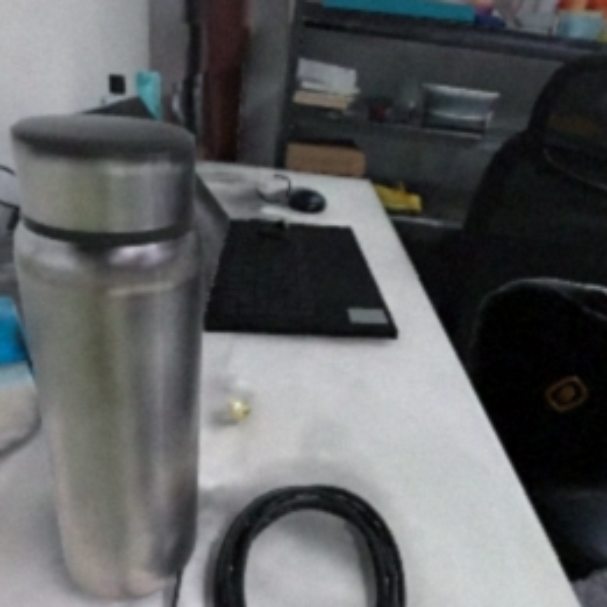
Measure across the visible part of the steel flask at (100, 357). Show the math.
Physical span: about 7.4 cm
Edges: (32, 360), (202, 353)
Span in the image = sqrt((202 - 32)^2 + (360 - 353)^2) = 170 px
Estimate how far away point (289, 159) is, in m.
1.563
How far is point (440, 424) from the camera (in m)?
0.447
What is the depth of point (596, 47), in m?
1.363
